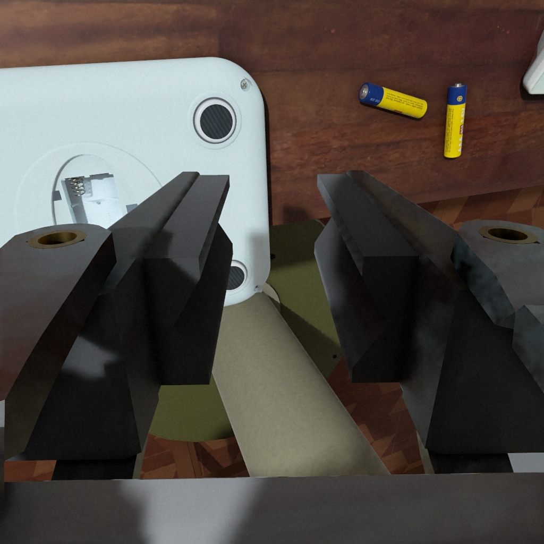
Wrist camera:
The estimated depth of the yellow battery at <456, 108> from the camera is 24.9 cm.
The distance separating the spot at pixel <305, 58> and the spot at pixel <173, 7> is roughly 6.8 cm.
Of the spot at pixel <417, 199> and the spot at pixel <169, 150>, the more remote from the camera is the spot at pixel <417, 199>.
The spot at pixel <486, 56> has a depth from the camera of 25.1 cm.
